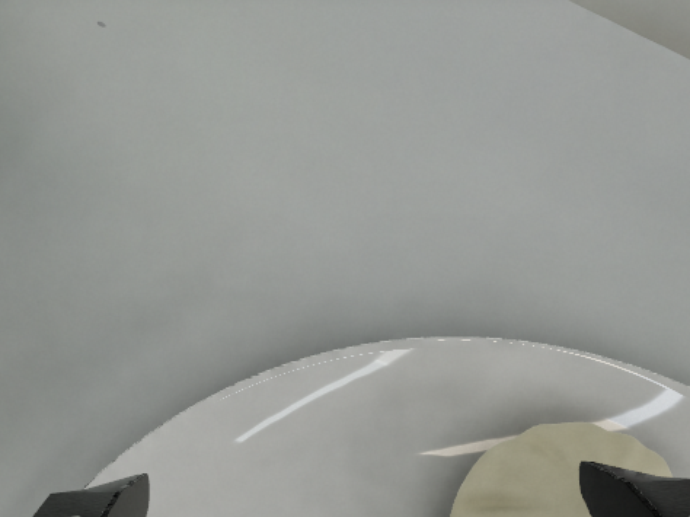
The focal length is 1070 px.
The forward distance from the fingertips along the gripper's pointing direction to the spot at pixel (x=112, y=194) is 21.5 cm.
To be level with the spot at pixel (x=482, y=444), the gripper must still advance 12.5 cm.
The Euclidean distance from the gripper fingertips to the spot at pixel (x=612, y=335) is 19.7 cm.
The gripper is lined up with the spot at pixel (x=112, y=194) once it moves 9.5 cm left and 4.9 cm up.
The spot at pixel (x=482, y=444) lies to the gripper's right.
